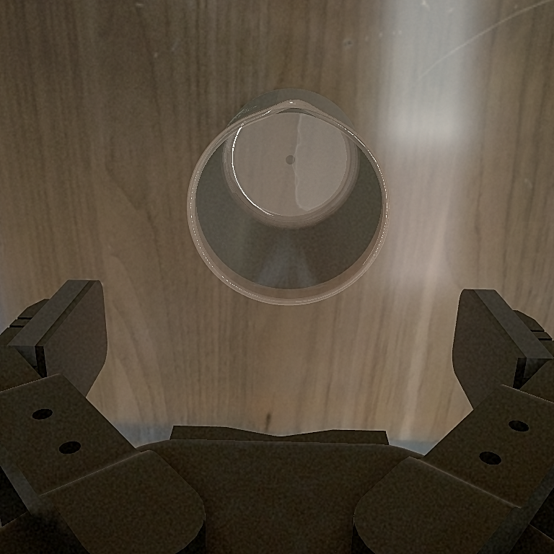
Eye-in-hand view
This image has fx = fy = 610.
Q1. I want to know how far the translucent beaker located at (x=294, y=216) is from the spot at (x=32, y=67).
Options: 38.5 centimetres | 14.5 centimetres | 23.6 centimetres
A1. 14.5 centimetres

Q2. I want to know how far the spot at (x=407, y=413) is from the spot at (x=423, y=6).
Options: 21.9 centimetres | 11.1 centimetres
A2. 21.9 centimetres

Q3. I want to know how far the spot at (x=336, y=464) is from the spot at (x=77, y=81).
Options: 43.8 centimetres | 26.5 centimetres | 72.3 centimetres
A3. 26.5 centimetres

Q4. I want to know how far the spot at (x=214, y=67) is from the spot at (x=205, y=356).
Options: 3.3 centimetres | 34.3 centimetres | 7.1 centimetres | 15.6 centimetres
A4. 15.6 centimetres

